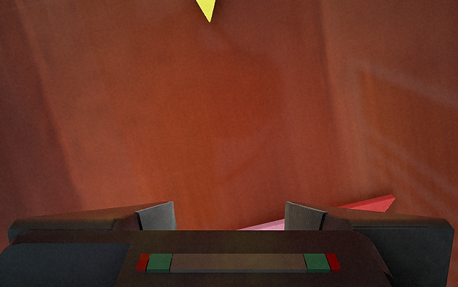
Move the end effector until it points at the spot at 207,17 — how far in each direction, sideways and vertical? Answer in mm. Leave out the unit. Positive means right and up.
[-10, 68]

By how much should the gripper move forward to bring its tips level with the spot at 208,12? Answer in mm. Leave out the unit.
62

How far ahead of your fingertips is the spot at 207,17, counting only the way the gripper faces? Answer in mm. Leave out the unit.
62

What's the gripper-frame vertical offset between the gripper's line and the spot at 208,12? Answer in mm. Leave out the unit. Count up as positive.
70

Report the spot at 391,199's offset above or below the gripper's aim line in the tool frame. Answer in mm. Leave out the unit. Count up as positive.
-23

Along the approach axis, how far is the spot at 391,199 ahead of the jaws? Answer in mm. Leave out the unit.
72

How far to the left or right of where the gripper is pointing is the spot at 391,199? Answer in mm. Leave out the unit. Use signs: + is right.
83

